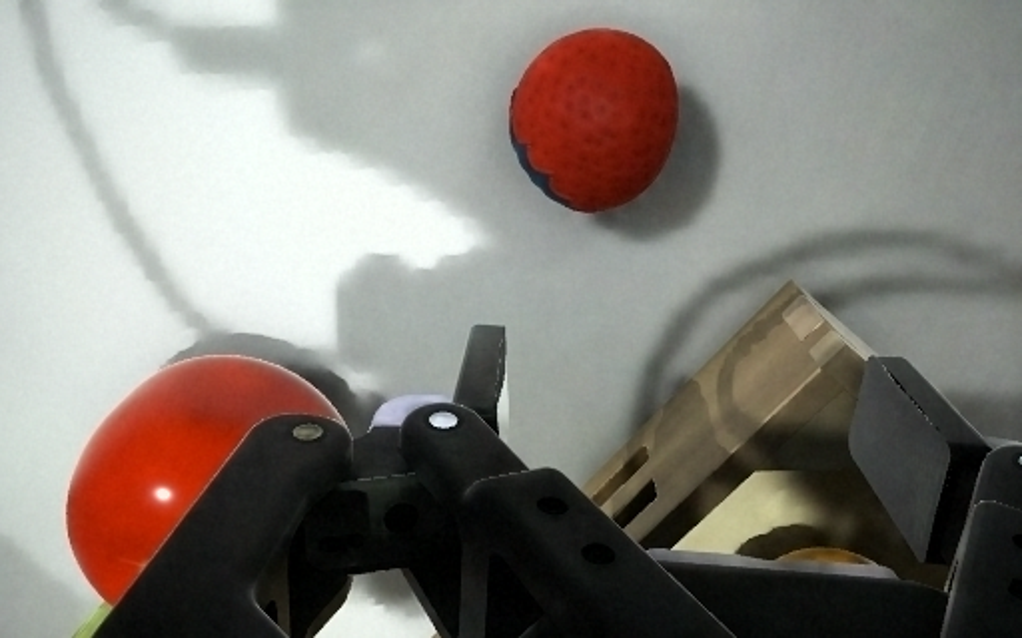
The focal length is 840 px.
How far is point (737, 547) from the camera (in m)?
0.28
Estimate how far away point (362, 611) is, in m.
0.30
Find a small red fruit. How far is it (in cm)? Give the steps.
Position in the image: (617, 80)
Opposite edges: (532, 181), (660, 53)
Size in the image = √((660 - 532)² + (181 - 53)²) = 181 px
True size ≈ 4.3 cm
Distance from the camera = focal length · true size / size in the image = 840 · 4.3 / 181 = 20.0 cm
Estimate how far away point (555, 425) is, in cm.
27.5
